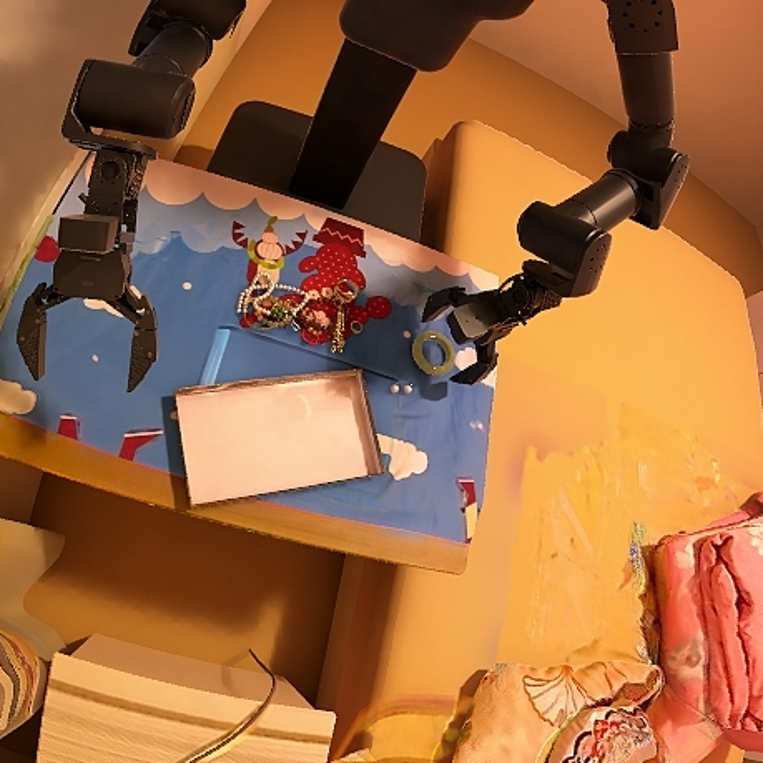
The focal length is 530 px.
Side to side, the width of the shallow open box is about 177 millimetres.
The shallow open box has a depth from the camera of 803 millimetres.
